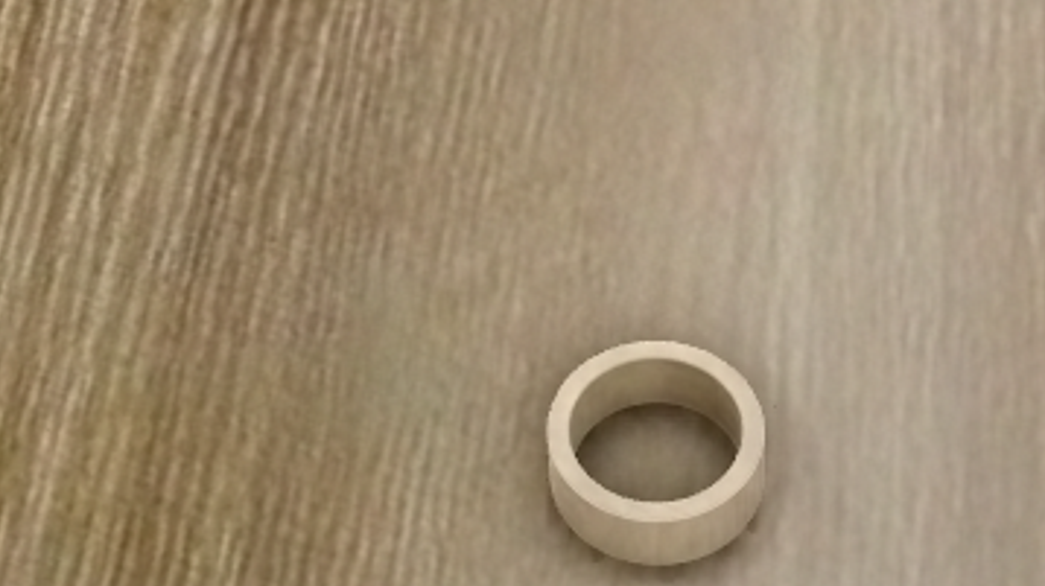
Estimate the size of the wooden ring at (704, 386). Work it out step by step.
True span: about 4.3 cm
Edge pixels: (655, 341), (655, 564)
Span in pixels = 564 - 341 = 223 px
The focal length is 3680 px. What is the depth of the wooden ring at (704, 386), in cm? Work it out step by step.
Distance from the camera = focal length * true span / span in pixels = 3680 * 4.3 / 223 = 71.0 cm
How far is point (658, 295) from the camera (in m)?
0.73
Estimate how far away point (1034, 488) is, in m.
0.69
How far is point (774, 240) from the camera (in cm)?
73.8
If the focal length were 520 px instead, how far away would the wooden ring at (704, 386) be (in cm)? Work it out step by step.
Distance from the camera = focal length * true span / span in pixels = 520 * 4.3 / 223 = 10.0 cm
